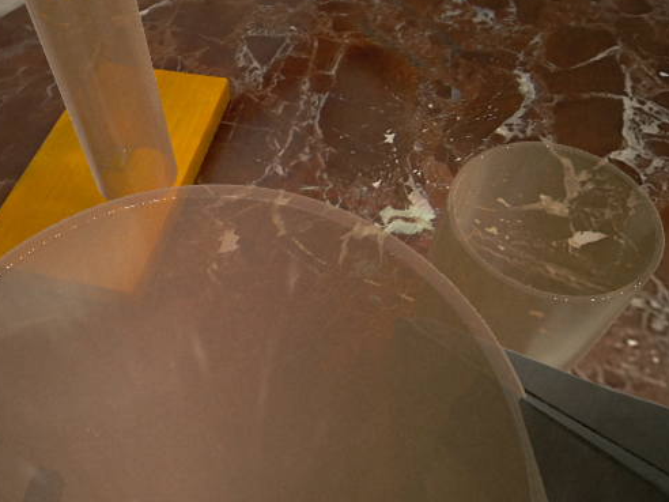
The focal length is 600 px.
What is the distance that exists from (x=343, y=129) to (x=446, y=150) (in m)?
0.082

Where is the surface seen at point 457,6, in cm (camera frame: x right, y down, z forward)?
(11.5, -23.3, 58.6)

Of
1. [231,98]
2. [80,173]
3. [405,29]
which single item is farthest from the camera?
[405,29]

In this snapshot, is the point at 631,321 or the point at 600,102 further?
the point at 600,102

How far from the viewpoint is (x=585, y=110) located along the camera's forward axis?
19.85 inches

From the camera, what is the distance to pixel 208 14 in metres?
0.568

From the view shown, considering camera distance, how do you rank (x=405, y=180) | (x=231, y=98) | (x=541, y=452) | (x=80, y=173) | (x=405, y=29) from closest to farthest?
(x=541, y=452) < (x=80, y=173) < (x=405, y=180) < (x=231, y=98) < (x=405, y=29)

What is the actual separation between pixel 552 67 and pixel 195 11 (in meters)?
0.331

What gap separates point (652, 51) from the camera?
0.552m

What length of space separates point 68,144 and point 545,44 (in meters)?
0.417

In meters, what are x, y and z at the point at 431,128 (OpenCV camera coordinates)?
(0.075, -0.097, 0.486)

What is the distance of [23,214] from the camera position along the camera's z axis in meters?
0.390

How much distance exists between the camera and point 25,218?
0.388 metres

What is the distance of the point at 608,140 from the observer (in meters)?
0.485

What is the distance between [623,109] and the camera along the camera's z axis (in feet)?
1.662

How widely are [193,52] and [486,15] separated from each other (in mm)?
274

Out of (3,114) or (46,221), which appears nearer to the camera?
(46,221)

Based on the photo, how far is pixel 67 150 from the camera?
0.427 m

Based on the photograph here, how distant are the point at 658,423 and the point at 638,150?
496mm

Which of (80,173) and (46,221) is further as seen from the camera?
(80,173)

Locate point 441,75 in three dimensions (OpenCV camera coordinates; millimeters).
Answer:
(89, -150, 525)

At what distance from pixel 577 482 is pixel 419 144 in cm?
45.3

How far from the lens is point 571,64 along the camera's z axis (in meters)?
0.538
